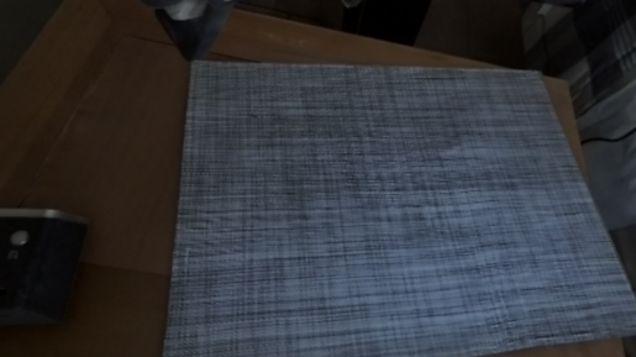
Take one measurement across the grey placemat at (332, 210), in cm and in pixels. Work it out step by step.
Actual span ≈ 44.4 cm
Edges: (175, 228), (587, 183)
Span in the image = √((587 − 175)² + (228 − 183)²) = 414 px
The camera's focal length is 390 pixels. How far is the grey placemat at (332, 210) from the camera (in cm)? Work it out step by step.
Distance from the camera = focal length × actual span / span in the image = 390 × 44.4 / 414 = 41.8 cm
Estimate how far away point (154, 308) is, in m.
0.32
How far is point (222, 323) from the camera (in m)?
0.32
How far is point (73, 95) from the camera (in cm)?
39.7
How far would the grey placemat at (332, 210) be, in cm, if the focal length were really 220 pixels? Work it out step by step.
Distance from the camera = focal length × actual span / span in the image = 220 × 44.4 / 414 = 23.6 cm
